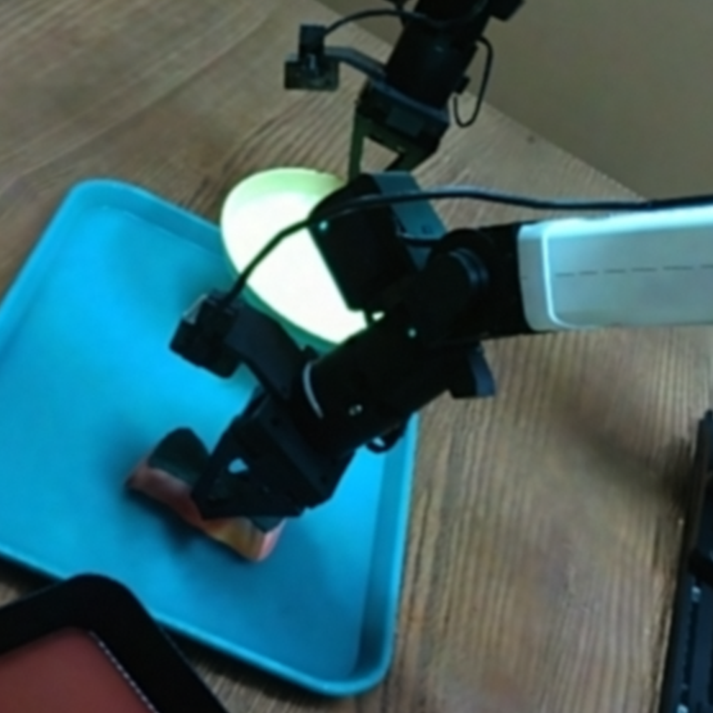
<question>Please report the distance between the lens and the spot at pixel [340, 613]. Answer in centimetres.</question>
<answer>88.9</answer>
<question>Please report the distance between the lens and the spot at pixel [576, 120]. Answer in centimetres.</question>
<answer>161.2</answer>
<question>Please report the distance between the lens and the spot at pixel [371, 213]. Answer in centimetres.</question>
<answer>80.2</answer>
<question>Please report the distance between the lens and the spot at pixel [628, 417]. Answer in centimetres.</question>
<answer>124.2</answer>
